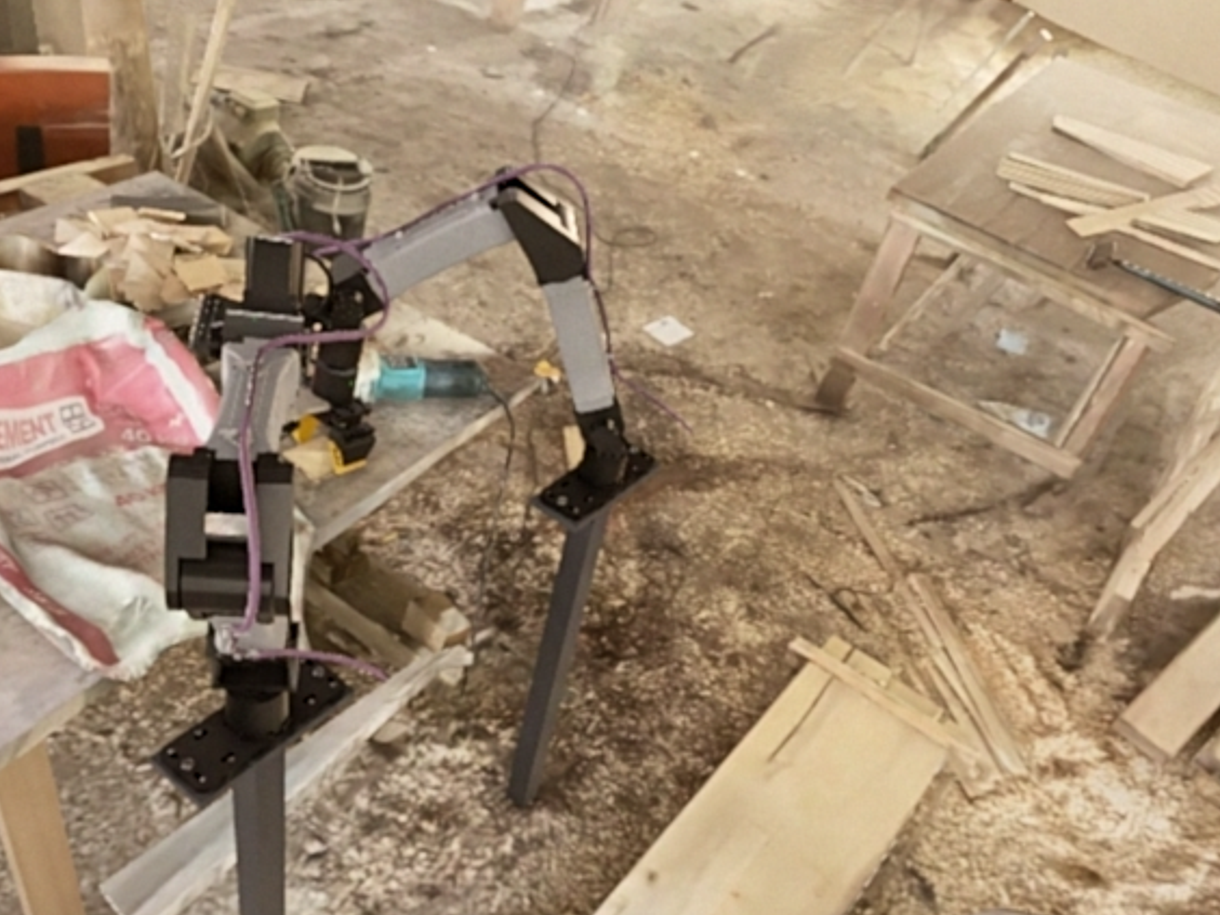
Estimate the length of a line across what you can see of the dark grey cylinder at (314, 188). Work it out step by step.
Real size ≈ 27.6 cm
Edges: (270, 182), (371, 197)
Apparent size = sqrt((371 - 270)^2 + (197 - 182)^2) = 102 px
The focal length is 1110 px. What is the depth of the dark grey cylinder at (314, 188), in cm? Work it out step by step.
Depth = focal length * real size / apparent size = 1110 * 27.6 / 102 = 300.4 cm
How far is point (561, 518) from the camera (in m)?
1.510
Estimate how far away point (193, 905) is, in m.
1.839
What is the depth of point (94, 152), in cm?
234.9
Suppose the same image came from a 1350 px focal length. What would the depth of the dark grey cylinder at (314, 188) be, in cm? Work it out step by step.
Depth = focal length * real size / apparent size = 1350 * 27.6 / 102 = 365.3 cm
